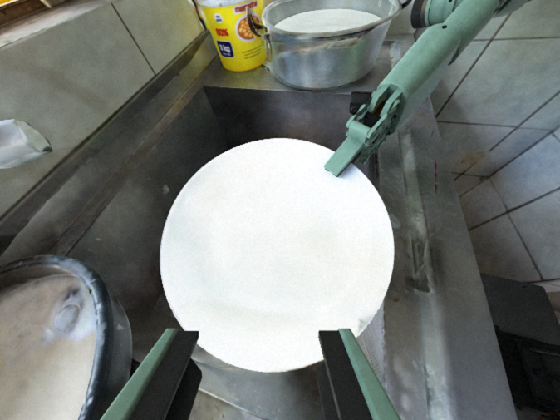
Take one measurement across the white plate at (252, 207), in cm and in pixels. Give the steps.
Real size ≈ 26.1 cm
Edge pixels: (178, 321), (373, 186)
Size in pixels = √((373 - 178)² + (321 - 186)²) = 237 px
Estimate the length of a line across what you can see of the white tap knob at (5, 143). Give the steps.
Real size ≈ 4.9 cm
Edge pixels: (0, 120), (11, 167)
Size in pixels = √((11 - 0)² + (167 - 120)²) = 48 px
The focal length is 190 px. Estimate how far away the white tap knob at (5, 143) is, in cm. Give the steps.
Depth = focal length · real size / size in pixels = 190 · 4.9 / 48 = 19.4 cm
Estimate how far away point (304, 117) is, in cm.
57.4
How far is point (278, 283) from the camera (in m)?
0.205
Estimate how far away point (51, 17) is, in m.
0.305
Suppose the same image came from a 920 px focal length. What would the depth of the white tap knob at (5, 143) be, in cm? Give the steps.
Depth = focal length · real size / size in pixels = 920 · 4.9 / 48 = 93.9 cm
